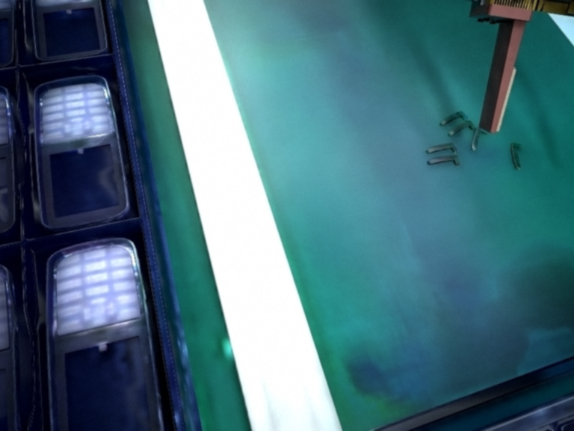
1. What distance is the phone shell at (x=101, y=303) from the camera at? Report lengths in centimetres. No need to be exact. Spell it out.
Twenty-eight centimetres.
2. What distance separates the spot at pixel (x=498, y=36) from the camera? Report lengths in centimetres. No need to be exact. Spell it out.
Thirty-two centimetres.
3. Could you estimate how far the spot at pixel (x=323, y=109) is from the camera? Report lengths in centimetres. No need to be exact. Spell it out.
Thirty-seven centimetres.
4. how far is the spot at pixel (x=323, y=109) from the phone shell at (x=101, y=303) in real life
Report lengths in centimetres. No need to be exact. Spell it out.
Twenty centimetres.
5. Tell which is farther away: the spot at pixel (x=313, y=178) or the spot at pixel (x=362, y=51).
The spot at pixel (x=362, y=51).
